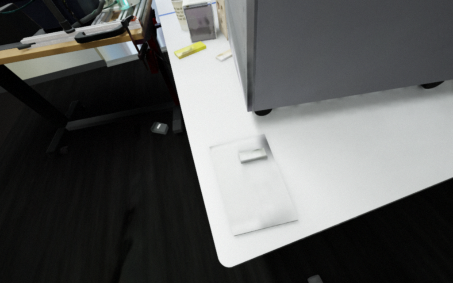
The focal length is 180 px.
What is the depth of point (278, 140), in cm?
42.9
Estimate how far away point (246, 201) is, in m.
0.34
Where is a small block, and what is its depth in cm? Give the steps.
Position in the image: (257, 153)
Edge pixels: (239, 158), (265, 152)
Apparent span = √((265 − 239)² + (158 − 152)²) = 27 px
True span ≈ 6.0 cm
Distance from the camera = focal length × true span ÷ apparent span = 180 × 6.0 ÷ 27 = 40.0 cm
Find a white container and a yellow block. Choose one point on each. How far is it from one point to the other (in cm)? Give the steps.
White container: at (203, 24), depth ≈ 71.8 cm
Yellow block: at (185, 53), depth ≈ 70.3 cm
Gap across the image ≈ 14.5 cm
Depth gap = 71.8 − 70.3 = 1.5 cm
Straight-line distance = √(gap across the image² + depth gap²) = √(14.5² + 1.5²) = 14.6 cm
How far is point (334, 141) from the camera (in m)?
0.41
